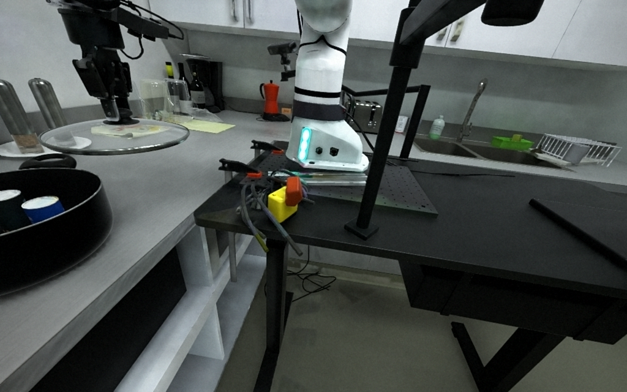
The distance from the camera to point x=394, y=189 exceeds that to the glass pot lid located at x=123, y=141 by 0.17 metres.
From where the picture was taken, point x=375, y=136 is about 1.45 metres away.
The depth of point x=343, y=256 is 1.49 metres.
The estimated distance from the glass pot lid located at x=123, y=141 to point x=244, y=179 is 0.23 metres.
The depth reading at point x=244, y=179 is 0.55 metres.
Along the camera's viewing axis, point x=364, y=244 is 0.39 metres out.
